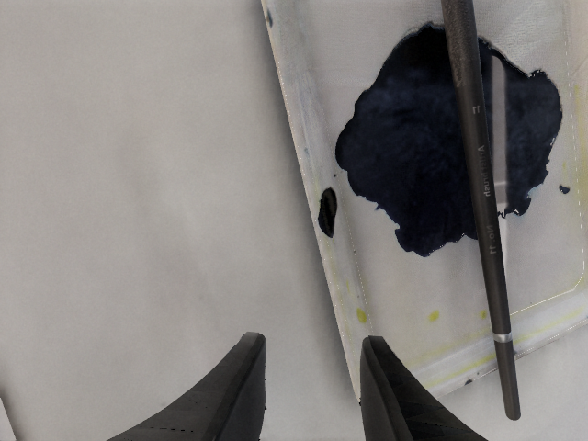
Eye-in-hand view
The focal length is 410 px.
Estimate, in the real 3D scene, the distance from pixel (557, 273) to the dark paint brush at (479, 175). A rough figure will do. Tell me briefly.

Measured point to point, pixel (557, 273) and the dark paint brush at (479, 175) are 11 centimetres apart.

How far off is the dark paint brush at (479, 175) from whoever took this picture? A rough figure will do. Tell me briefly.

The depth of the dark paint brush at (479, 175) is 20 centimetres.

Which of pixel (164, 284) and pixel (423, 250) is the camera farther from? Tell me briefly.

Ranking pixel (164, 284) and pixel (423, 250) by depth, the farther comes out as pixel (423, 250).

